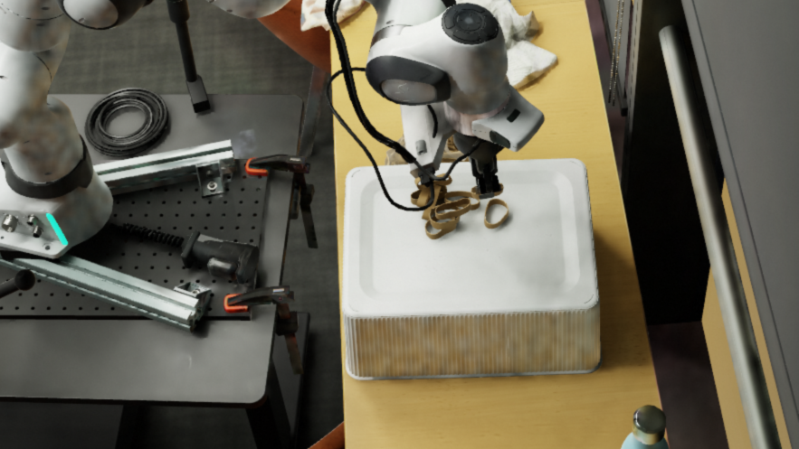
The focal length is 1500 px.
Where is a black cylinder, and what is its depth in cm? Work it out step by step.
Position in the image: (220, 262)
Endpoints: (181, 245), (256, 266)
Size in pixels = √((256 - 181)² + (266 - 245)²) = 78 px
Actual size ≈ 12.1 cm
Depth = focal length × actual size / size in pixels = 1500 × 12.1 / 78 = 232.7 cm
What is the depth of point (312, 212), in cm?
335.8
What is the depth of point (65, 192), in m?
2.242
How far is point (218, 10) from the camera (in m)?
3.793
